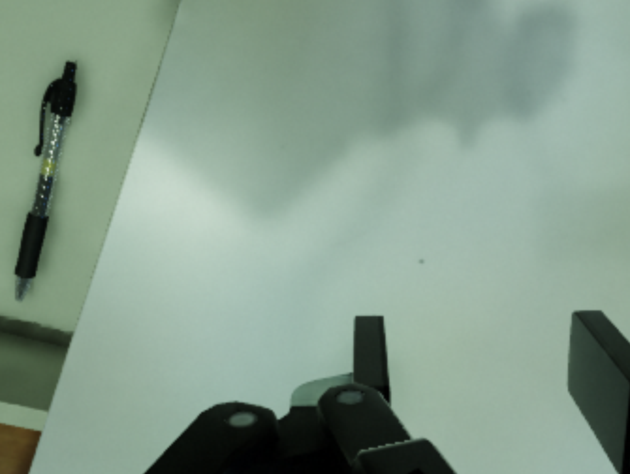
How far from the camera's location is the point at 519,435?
34.0cm

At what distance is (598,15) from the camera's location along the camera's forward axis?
0.283m

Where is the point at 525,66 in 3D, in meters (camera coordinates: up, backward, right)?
(0.071, -0.286, 0.088)

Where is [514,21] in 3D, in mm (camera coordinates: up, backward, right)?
(88, -280, 82)

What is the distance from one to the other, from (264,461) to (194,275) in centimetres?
18.8

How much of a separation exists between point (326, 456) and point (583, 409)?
7.0 cm

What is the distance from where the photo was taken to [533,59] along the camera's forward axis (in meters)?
0.285

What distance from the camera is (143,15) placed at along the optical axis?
396 mm

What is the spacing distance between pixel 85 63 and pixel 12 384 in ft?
0.591

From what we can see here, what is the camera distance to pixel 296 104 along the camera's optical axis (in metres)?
0.280

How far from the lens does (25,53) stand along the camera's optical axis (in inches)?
15.57

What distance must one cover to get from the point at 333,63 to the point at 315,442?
7.50 inches

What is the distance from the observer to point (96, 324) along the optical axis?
0.297m

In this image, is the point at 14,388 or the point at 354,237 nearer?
the point at 354,237

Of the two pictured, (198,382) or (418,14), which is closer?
(418,14)

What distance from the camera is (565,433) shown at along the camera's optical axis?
1.125 feet

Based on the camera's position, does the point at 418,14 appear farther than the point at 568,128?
No
